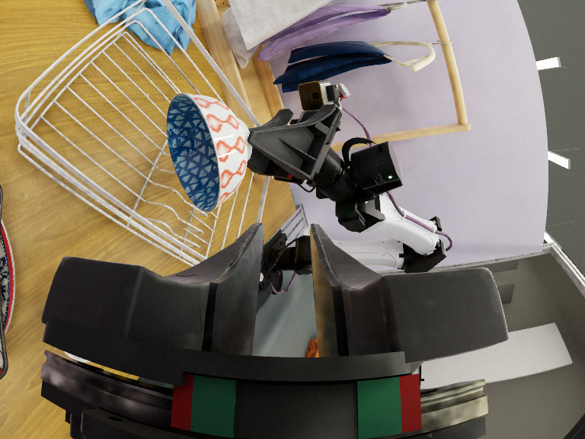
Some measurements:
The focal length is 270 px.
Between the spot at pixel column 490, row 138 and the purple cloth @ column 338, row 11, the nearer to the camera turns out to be the purple cloth @ column 338, row 11.
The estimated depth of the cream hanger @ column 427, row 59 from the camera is 37.2 cm.
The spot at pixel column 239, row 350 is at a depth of 9.1 cm.
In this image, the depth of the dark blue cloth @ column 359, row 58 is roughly 52.4 cm.
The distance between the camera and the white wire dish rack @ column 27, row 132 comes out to 13.7 cm.
